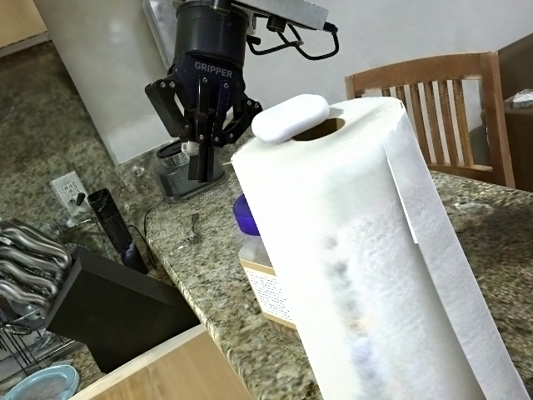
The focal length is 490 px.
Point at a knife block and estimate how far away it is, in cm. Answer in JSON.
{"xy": [127, 299], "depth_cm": 83.3}
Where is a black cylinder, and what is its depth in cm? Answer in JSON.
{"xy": [104, 210], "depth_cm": 113.1}
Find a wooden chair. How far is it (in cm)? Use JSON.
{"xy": [504, 173], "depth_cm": 127.2}
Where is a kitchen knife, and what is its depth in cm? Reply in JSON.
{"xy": [12, 290], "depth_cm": 78.8}
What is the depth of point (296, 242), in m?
0.353
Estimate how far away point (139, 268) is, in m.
1.197
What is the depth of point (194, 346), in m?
0.831
